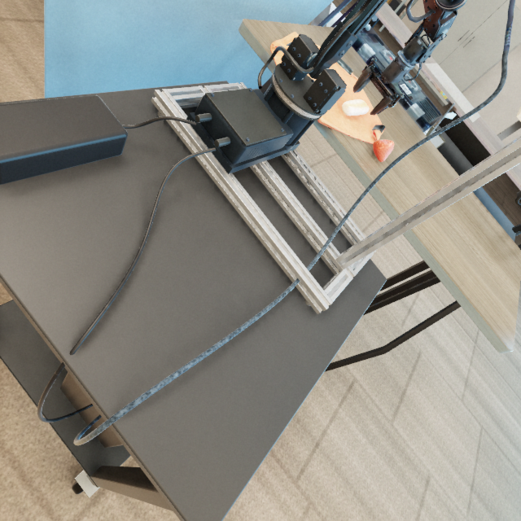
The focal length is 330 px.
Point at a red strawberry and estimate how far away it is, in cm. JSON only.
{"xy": [383, 146], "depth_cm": 66.5}
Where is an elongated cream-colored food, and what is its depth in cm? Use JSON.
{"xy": [356, 107], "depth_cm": 69.5}
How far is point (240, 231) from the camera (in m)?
0.46
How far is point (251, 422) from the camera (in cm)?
34.4
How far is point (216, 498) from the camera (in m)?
0.30
